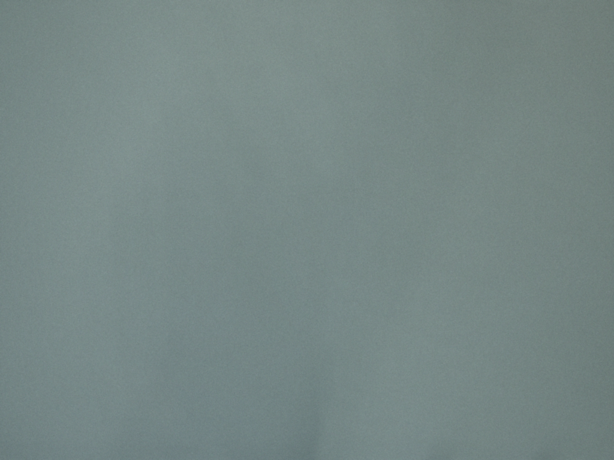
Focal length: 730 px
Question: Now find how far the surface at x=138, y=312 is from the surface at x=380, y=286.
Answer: Roughly 40 millimeters in a straight line.

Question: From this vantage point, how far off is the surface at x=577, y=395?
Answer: Around 122 millimeters.

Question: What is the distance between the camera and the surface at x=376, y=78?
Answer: About 115 millimeters.

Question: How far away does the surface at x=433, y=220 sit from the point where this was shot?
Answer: It's roughly 118 millimeters from the lens.

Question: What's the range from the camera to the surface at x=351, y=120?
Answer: 116 millimeters or so.

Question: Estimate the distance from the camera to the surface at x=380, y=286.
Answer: The camera is 119 millimeters from the surface at x=380, y=286.

